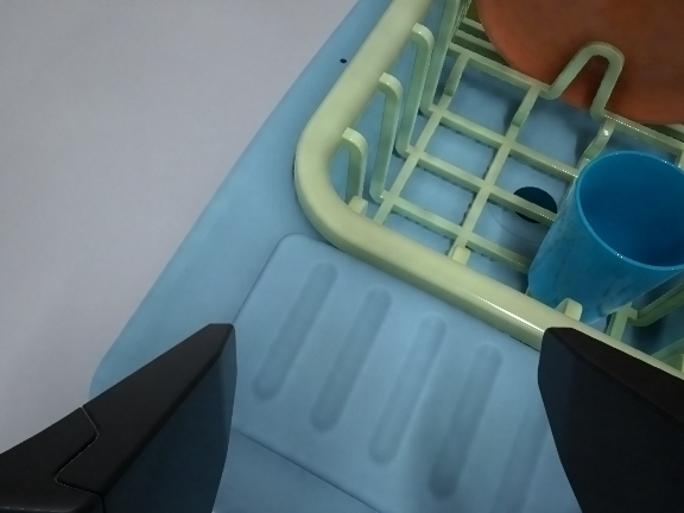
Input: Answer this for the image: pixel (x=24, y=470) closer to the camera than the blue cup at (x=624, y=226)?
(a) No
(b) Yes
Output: (b) Yes
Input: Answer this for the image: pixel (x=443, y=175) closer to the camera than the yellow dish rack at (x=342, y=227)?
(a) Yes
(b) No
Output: (b) No
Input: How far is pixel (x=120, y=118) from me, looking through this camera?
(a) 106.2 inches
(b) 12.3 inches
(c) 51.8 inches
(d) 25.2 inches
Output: (b) 12.3 inches
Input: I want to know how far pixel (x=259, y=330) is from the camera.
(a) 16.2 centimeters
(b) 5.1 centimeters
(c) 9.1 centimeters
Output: (a) 16.2 centimeters
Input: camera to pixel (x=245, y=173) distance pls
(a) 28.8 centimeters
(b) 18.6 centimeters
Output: (b) 18.6 centimeters
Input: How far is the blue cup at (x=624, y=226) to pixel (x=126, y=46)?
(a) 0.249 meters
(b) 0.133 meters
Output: (a) 0.249 meters
